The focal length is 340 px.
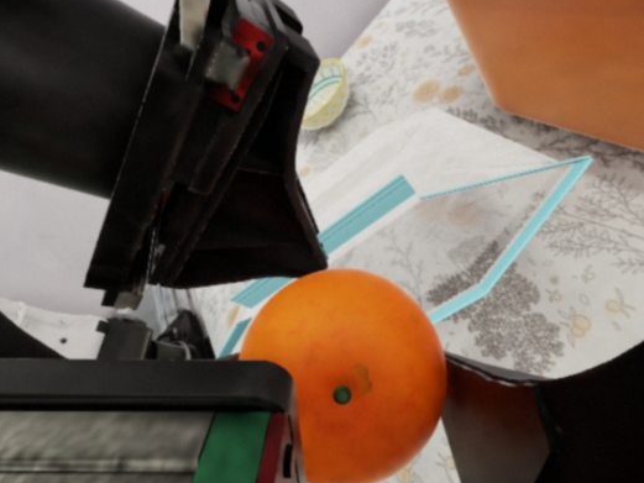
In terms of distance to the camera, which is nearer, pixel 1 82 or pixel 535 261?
pixel 1 82

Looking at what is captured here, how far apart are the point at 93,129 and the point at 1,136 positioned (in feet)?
0.061

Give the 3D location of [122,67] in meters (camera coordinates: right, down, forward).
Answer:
(-0.048, -0.043, 0.088)

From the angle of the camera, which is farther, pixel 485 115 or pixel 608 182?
pixel 485 115

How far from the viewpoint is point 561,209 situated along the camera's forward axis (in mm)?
283

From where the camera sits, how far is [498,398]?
3.14 inches

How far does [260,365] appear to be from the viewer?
0.089 ft

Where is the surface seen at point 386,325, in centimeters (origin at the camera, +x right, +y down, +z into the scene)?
(2.1, 2.6, 10.5)

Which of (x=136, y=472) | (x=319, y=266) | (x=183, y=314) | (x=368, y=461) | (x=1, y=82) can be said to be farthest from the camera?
(x=183, y=314)

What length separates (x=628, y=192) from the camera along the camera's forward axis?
0.257 meters

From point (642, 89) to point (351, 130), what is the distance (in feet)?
1.170

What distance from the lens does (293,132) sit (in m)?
0.102

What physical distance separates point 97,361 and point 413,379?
0.308 feet

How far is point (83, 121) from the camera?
0.087 meters

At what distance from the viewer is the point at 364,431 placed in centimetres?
10.2

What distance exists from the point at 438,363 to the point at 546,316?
20.5 cm

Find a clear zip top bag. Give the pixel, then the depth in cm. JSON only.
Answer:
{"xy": [382, 180], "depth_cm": 24.6}

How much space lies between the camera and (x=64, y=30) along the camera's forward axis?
8.2cm
